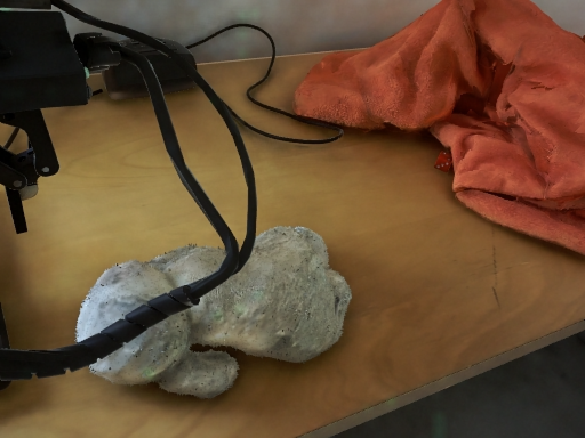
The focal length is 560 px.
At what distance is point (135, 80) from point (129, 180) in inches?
5.83

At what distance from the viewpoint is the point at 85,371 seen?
360 millimetres

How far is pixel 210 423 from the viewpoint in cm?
34.6

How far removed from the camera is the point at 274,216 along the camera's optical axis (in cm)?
49.4

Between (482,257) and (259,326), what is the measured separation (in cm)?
24.0

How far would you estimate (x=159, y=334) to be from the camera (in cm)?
31.9

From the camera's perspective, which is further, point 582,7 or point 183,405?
point 582,7

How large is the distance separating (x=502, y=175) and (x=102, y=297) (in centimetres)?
38.2

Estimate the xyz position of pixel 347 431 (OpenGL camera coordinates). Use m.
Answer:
(0.060, -0.229, -0.602)

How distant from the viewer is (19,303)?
0.391 meters

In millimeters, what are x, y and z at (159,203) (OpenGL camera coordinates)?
(-115, 13, -486)

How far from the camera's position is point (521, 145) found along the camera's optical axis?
0.560m

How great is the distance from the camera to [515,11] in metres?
0.565

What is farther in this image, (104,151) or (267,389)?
(104,151)

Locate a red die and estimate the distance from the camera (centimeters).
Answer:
(445, 157), 57.4 centimeters

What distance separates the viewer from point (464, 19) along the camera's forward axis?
1.852 ft

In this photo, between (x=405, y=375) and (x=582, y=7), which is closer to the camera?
(x=405, y=375)

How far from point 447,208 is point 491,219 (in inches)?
1.65
